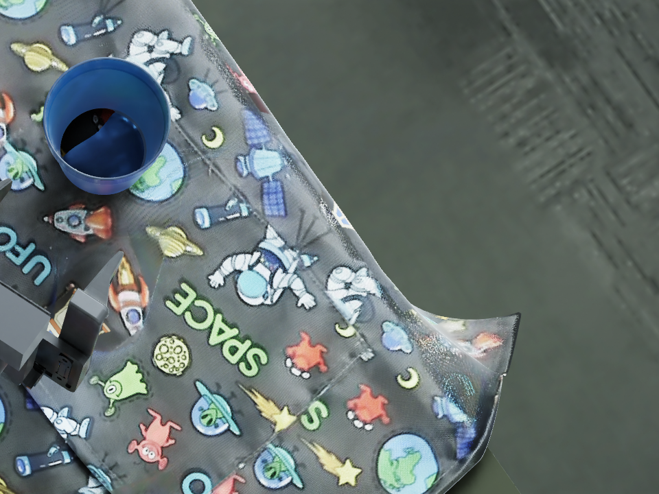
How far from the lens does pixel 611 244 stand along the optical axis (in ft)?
7.797

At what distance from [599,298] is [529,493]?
0.195m

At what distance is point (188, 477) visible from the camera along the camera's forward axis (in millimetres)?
1529

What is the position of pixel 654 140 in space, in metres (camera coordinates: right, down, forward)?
(0.308, -0.100, 2.400)

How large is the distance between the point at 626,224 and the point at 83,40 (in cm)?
92.1

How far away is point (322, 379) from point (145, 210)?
0.495 feet

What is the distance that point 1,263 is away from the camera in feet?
5.028

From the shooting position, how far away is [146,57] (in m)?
1.578

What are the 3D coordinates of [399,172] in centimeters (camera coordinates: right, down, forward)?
(6.5, -7.0, 236.6)

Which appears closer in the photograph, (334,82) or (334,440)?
(334,440)

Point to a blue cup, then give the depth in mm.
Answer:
(122, 137), 1563 mm

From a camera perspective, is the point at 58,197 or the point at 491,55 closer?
the point at 58,197

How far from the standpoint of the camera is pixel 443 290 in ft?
7.711

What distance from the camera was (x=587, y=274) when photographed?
2368 millimetres

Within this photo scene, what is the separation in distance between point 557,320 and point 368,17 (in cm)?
33.7

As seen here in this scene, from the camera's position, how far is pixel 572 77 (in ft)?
7.882

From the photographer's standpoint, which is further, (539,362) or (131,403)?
(539,362)

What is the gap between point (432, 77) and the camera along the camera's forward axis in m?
2.387
